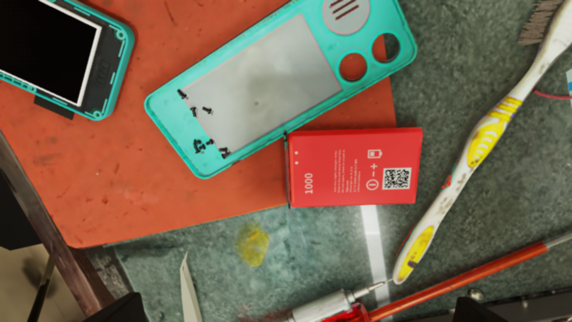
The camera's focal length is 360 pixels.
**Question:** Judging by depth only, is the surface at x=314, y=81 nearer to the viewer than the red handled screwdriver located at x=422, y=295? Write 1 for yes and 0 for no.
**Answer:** 1

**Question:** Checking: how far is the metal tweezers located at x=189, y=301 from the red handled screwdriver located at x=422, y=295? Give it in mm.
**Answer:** Roughly 143 mm.

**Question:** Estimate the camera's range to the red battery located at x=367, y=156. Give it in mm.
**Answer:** That's 181 mm.

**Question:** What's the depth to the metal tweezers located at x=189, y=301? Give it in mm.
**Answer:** 222 mm from the camera.

